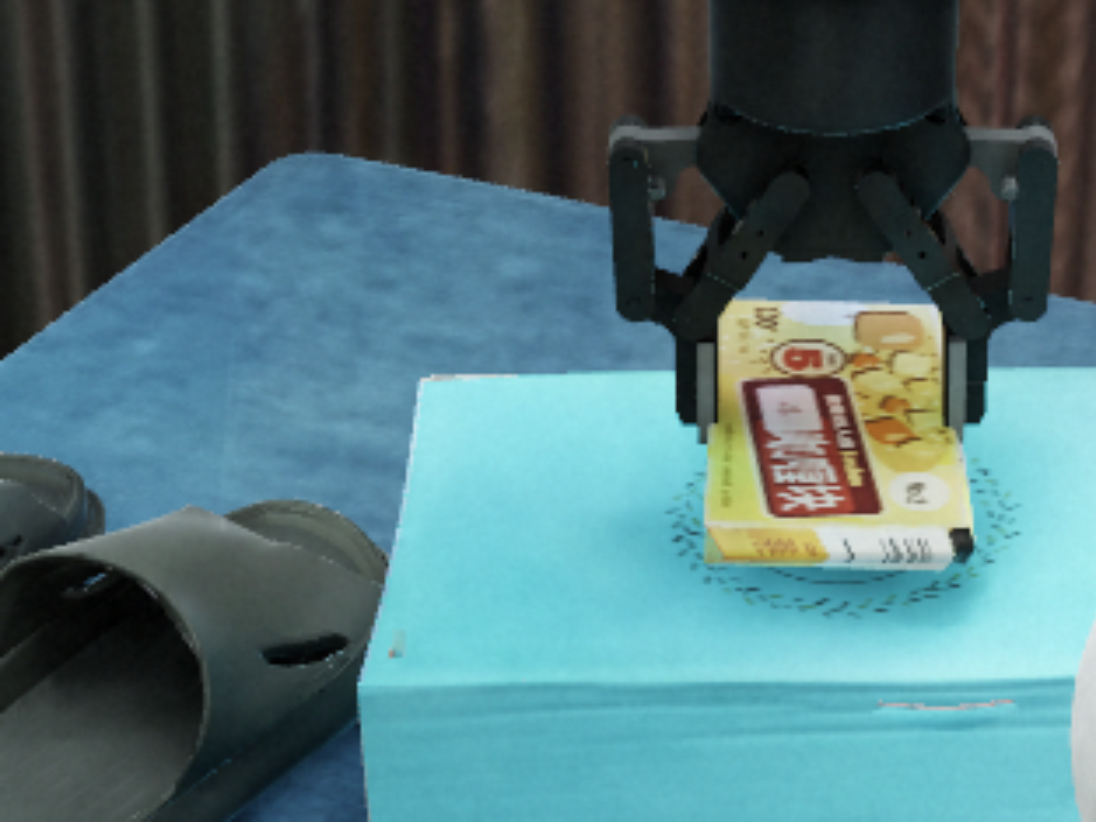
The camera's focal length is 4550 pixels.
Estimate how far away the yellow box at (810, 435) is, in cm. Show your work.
Real size ≈ 7.7 cm
Opposite edges: (707, 435), (955, 435)
Size in pixels = 955 − 707 = 248 px
Distance from the camera = focal length × real size / size in pixels = 4550 × 7.7 / 248 = 141.3 cm
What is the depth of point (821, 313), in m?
1.488
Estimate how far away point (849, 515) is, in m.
1.372
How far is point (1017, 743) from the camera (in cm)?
135.9
